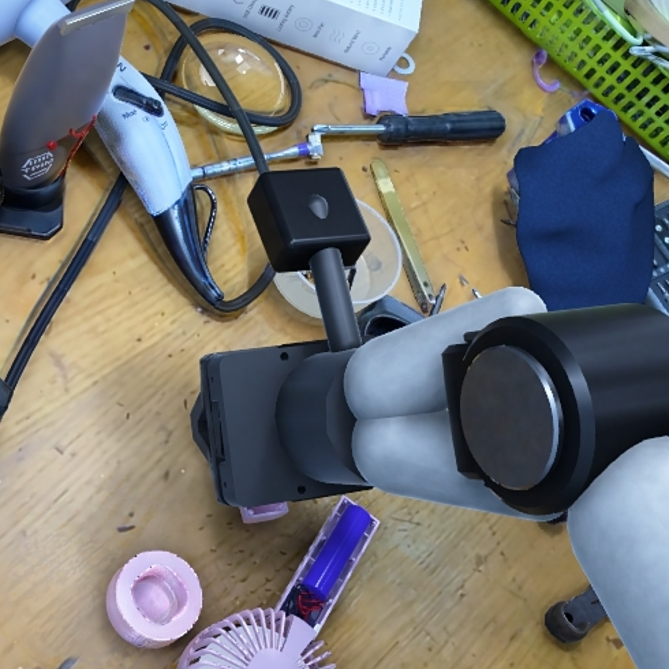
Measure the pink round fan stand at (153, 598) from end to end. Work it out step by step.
Physical size: about 4.5 cm
Edges: (118, 634), (188, 565)
Apparent size = sqrt((188 - 118)^2 + (634 - 565)^2) = 98 px
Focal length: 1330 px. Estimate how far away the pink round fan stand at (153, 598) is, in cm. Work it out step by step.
Distance from the camera = focal length * physical size / apparent size = 1330 * 4.5 / 98 = 61.1 cm
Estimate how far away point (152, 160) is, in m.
0.707
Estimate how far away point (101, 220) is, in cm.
71.8
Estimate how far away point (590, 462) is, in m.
0.400
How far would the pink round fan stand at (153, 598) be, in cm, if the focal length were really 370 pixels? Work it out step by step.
Distance from the camera = focal length * physical size / apparent size = 370 * 4.5 / 98 = 17.0 cm
